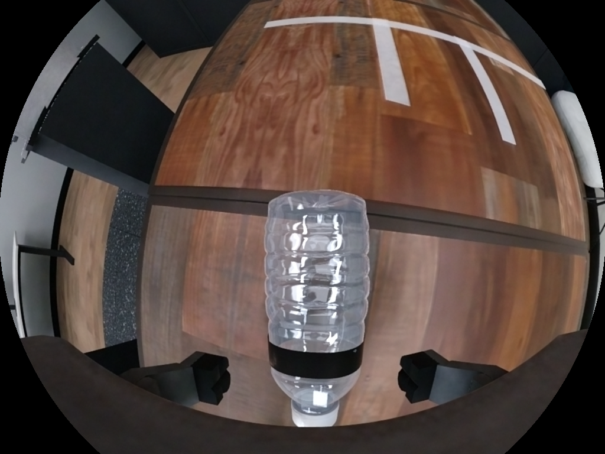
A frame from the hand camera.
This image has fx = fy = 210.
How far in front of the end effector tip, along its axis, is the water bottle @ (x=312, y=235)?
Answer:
Approx. 1.1 cm.
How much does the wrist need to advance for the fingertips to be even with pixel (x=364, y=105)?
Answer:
About 6.6 cm, forward only.
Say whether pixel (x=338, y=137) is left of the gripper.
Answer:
no
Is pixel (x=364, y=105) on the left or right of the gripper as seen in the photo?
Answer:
Confirmed: right.
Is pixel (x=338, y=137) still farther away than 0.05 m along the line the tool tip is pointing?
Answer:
yes
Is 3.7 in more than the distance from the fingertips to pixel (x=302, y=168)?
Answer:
no
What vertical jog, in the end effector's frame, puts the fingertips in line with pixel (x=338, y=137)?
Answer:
Go 15.1 cm up.
